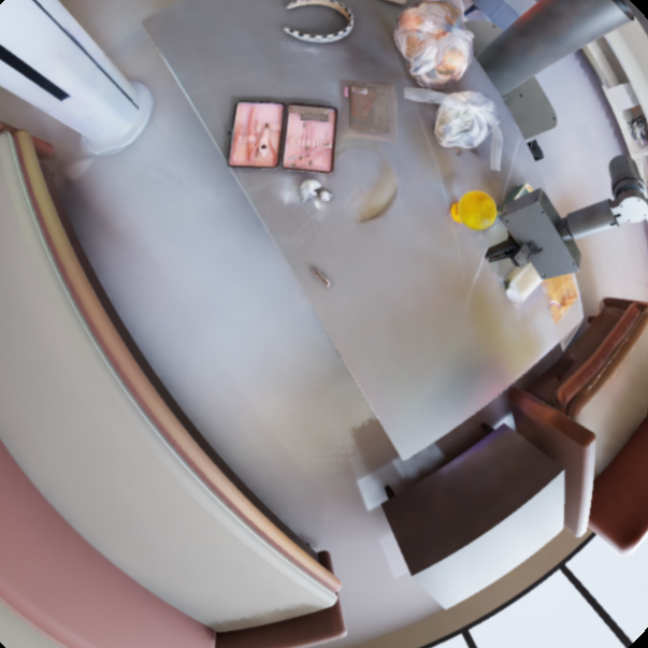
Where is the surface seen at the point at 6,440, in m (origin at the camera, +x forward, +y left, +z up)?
(0.583, 1.047, -0.388)

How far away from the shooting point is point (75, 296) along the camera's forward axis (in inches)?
24.43

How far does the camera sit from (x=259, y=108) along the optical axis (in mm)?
503

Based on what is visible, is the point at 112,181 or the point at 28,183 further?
the point at 112,181

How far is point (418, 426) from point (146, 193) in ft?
3.661

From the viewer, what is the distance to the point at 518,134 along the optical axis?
58.3 cm

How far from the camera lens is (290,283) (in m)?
1.029

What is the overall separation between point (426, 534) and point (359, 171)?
1.131 metres

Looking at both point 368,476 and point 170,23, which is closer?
point 170,23

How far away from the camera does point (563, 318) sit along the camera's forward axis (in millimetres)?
700

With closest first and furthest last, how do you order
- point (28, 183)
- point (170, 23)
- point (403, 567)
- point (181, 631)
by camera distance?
point (170, 23) → point (28, 183) → point (181, 631) → point (403, 567)

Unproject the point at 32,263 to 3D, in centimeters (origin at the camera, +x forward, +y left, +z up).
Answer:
(52.1, 72.8, 15.1)

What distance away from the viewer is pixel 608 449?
3.043ft

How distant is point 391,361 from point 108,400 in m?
0.682

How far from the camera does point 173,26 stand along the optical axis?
1.385 feet

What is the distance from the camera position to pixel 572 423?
79.6 centimetres

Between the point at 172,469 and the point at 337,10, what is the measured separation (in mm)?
1219

